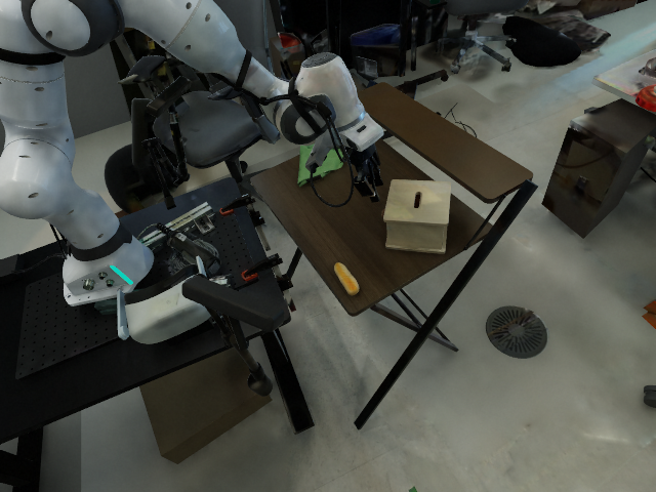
### Let me know whether the yellow toy bread near x=339, y=270 is farther from the camera than 1.3 metres. (Y/N)
N

### Who's farther from the camera here, the white wooden box near x=425, y=228 or the white headset near x=162, y=316?
The white wooden box

### Figure out whether point x=309, y=264 or point x=195, y=196 is nearer the camera.
Point x=195, y=196

### Which one is more distant from the lens: point x=561, y=444 or point x=413, y=153?
Point x=413, y=153

### For point x=453, y=137 and point x=171, y=17, which is farther from the camera?
Point x=453, y=137

